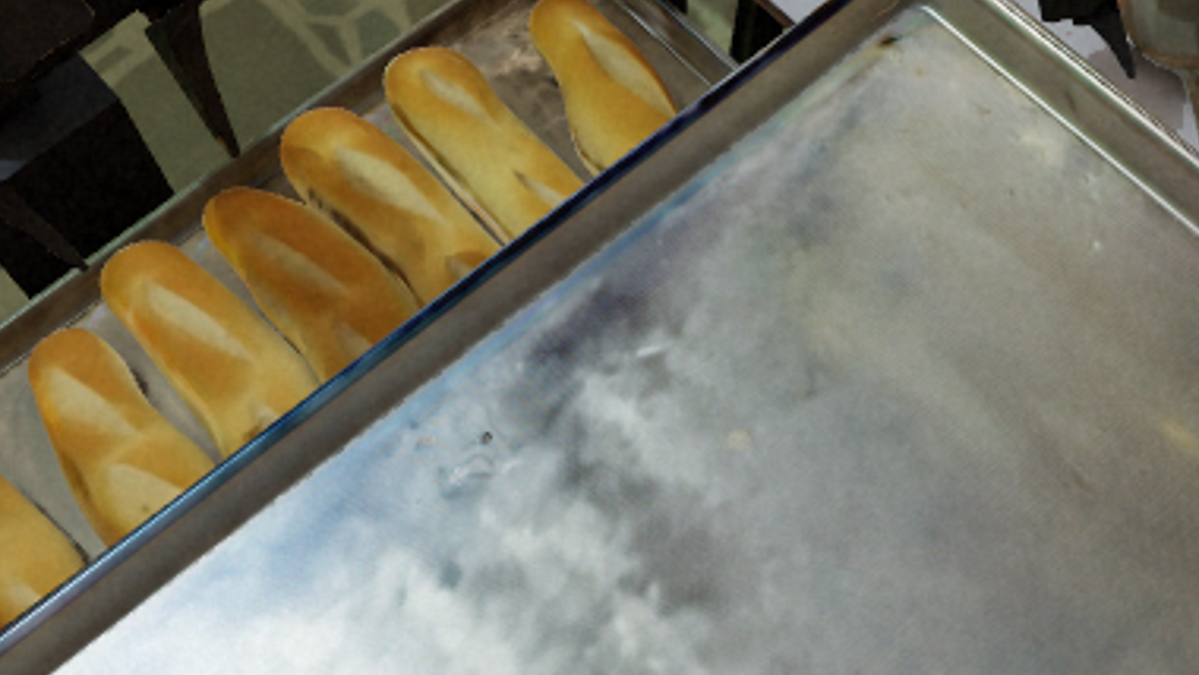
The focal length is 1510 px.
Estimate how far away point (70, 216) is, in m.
1.14
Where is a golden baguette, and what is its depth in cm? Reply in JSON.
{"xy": [478, 165], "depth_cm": 101.0}
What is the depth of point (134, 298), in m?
0.98
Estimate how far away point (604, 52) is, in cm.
103.8
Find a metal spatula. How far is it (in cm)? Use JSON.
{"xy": [1175, 20], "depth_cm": 110.1}
